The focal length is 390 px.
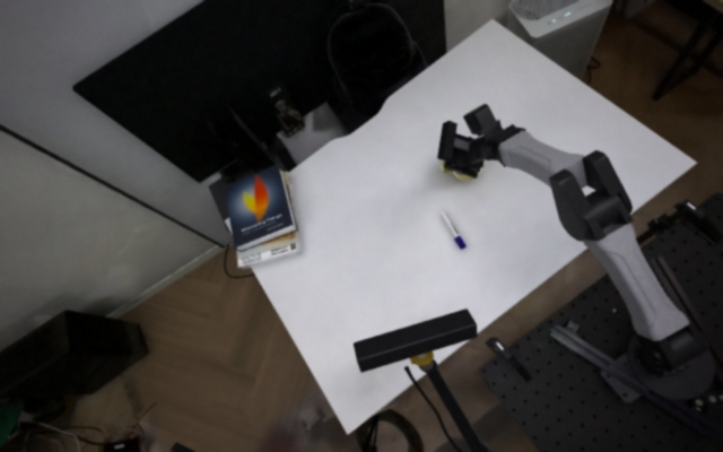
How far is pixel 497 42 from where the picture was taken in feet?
4.413

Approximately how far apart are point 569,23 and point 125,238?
2108mm

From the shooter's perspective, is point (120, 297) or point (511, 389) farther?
point (120, 297)

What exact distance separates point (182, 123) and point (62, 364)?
3.816 feet

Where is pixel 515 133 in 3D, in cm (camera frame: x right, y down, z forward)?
(32.4, -19.3, 81.0)

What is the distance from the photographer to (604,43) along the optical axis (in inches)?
80.93

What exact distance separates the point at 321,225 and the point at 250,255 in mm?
249

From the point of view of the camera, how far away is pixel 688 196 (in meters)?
1.692

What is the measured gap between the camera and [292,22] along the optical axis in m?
1.296

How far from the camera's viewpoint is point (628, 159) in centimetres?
109.8

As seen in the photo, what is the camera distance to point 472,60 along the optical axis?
134.4cm

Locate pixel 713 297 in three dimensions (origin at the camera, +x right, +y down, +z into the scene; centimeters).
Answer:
(71.1, 14.5, 78.0)

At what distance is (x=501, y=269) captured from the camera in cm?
107.7

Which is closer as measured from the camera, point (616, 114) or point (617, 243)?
point (617, 243)

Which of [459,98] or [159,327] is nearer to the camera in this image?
[459,98]

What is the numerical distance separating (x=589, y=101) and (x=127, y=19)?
1.362 metres

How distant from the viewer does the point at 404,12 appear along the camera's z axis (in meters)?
1.502
